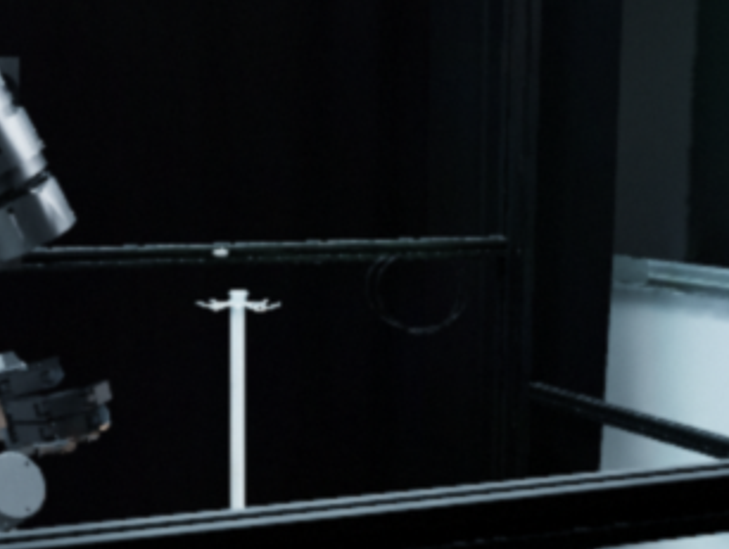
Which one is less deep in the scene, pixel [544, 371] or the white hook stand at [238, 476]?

white hook stand at [238, 476]

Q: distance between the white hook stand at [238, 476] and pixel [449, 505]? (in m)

1.27

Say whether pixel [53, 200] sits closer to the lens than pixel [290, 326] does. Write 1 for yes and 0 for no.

1

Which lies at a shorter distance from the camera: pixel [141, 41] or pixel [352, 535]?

pixel [352, 535]

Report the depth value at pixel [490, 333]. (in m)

3.52

